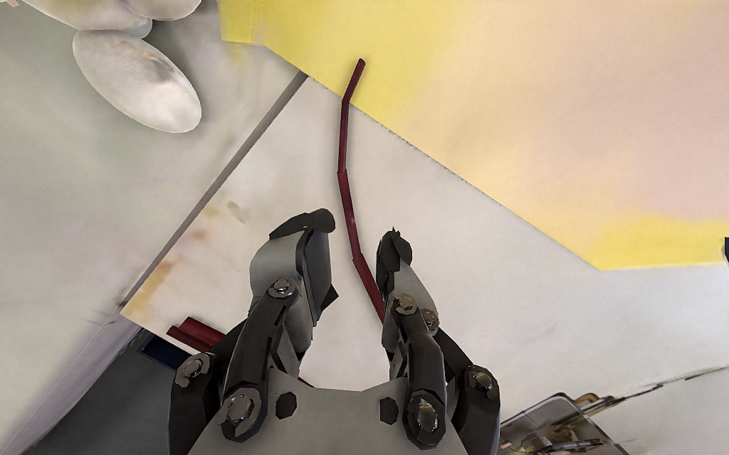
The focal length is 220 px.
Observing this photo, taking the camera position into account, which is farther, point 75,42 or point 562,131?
point 562,131

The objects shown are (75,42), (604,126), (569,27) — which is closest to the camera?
(75,42)

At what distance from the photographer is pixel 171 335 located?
0.851ft

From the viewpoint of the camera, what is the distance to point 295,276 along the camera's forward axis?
0.083 metres

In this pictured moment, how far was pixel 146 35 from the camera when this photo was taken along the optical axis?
16.9 centimetres

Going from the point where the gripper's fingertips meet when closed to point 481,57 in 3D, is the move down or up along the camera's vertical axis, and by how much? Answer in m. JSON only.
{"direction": "up", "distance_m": 0.141}

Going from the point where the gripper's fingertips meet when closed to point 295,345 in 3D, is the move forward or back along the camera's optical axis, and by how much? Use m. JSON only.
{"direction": "back", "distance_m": 0.036}

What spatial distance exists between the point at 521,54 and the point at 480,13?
0.045 meters

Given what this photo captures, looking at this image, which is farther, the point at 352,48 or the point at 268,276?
the point at 352,48

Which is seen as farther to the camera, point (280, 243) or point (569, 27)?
point (569, 27)

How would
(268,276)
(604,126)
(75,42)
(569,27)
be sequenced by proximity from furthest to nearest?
(604,126) → (569,27) → (75,42) → (268,276)

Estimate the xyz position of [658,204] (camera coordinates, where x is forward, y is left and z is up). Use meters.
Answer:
(0.218, -0.292, 0.023)

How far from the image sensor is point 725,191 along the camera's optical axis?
0.704 ft

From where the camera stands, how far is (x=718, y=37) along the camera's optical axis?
17.1 cm

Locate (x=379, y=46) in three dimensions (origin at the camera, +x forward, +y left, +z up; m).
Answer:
(0.169, -0.012, 0.140)

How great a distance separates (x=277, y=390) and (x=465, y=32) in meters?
0.242

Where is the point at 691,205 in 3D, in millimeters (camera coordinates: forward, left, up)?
(219, -326, 22)

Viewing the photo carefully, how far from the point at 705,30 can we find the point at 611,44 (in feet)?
0.233

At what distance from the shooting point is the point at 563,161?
0.202 meters

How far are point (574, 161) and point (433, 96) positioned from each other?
146mm

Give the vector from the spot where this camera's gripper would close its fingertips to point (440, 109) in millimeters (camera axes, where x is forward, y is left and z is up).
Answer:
(55, -68, 107)

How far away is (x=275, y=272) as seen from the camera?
0.269 feet

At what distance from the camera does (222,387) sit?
0.067 m

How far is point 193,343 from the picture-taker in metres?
0.264

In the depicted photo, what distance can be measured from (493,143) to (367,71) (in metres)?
0.125

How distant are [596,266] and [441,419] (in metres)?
0.305

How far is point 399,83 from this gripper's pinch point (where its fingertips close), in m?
0.136
